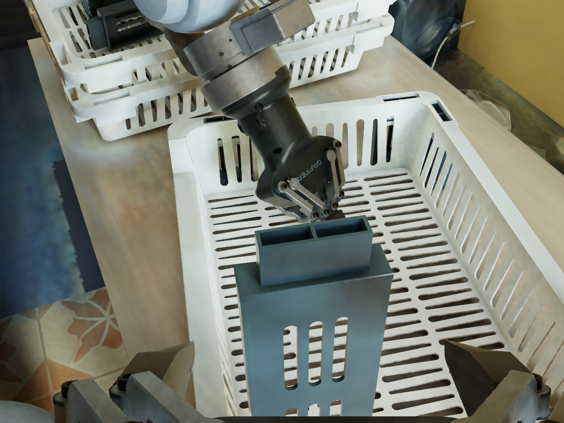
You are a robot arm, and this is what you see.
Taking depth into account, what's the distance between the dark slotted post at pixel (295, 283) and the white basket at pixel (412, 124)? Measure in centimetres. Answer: approximately 49.8 cm
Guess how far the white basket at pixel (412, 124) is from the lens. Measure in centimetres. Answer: approximately 67.8 cm
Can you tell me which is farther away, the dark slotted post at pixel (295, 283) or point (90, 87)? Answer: point (90, 87)
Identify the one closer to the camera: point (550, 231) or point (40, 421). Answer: point (550, 231)
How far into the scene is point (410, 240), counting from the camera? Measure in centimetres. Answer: approximately 63.3 cm
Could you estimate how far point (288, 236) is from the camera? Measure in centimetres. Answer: approximately 21.1 cm
